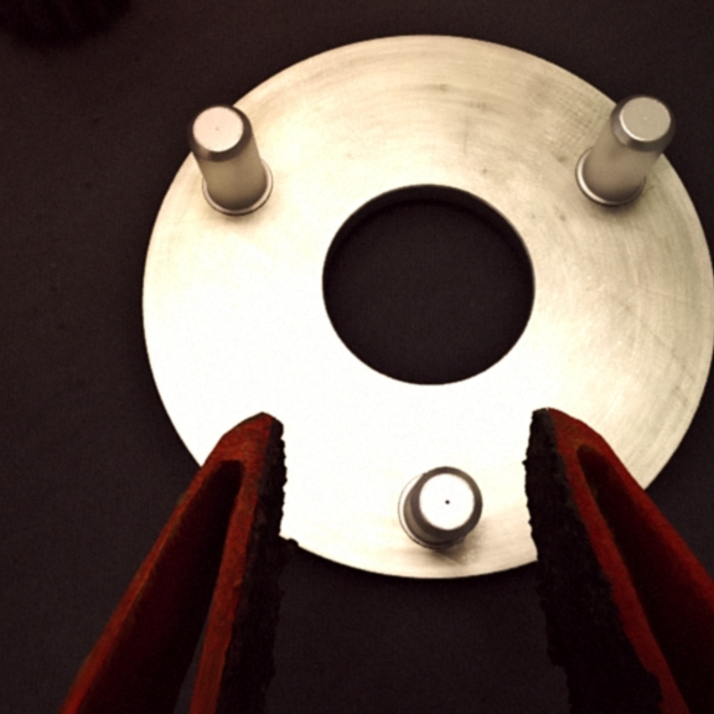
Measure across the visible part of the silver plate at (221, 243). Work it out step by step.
True size ≈ 13.6 cm
Edges: (429, 34), (429, 578)
Size in pixels = 578 - 34 = 544 px
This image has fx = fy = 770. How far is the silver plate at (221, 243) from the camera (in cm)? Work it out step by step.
Distance = focal length × true size / size in pixels = 770 × 13.6 / 544 = 19.2 cm
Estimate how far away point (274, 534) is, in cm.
9.4
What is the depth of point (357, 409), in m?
0.18
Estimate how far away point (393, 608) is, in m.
0.17
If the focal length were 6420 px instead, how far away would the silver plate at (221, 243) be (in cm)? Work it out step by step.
Distance = focal length × true size / size in pixels = 6420 × 13.6 / 544 = 160.5 cm
